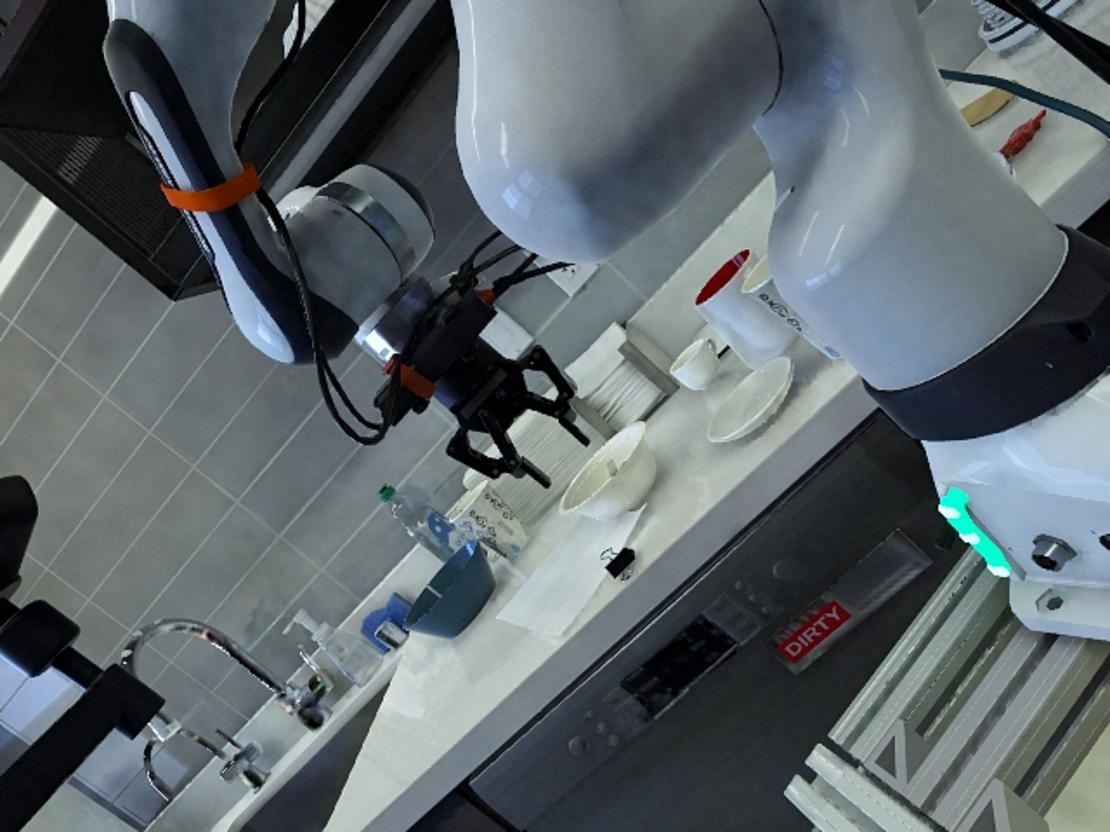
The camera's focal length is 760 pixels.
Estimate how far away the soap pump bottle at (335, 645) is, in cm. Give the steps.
Real size ≈ 18.4 cm
Edges: (294, 617), (374, 672)
Apparent size = sqrt((374 - 294)^2 + (672 - 617)^2) = 97 px
Depth = focal length * real size / apparent size = 760 * 18.4 / 97 = 144.2 cm
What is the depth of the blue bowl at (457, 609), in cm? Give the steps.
Real size ≈ 14.3 cm
Edges: (425, 634), (485, 558)
Apparent size = sqrt((485 - 425)^2 + (634 - 558)^2) = 97 px
Depth = focal length * real size / apparent size = 760 * 14.3 / 97 = 112.0 cm
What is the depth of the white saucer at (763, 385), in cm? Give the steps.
Real size ≈ 11.3 cm
Edges: (713, 441), (792, 363)
Apparent size = sqrt((792 - 713)^2 + (441 - 363)^2) = 111 px
Depth = focal length * real size / apparent size = 760 * 11.3 / 111 = 77.4 cm
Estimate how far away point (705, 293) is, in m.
0.936
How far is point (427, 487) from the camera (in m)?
1.415
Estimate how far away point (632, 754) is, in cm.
82.3
